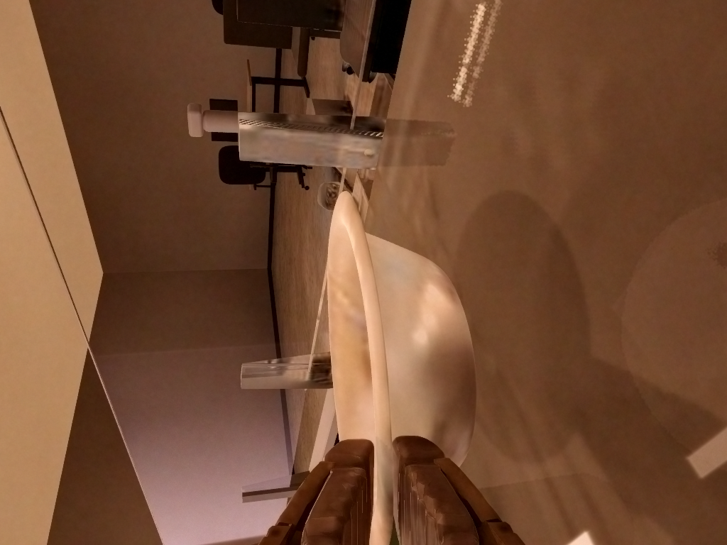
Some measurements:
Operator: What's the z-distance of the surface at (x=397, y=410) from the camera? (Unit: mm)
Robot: 160mm.
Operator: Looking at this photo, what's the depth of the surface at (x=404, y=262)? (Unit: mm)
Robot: 190mm from the camera.
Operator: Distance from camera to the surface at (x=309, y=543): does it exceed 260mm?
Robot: nope
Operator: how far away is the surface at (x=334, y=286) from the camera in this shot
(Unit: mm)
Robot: Close to 267mm.
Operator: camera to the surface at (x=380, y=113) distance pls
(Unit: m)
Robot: Somewhere near 1.872m.
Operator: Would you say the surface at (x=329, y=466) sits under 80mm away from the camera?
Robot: nope
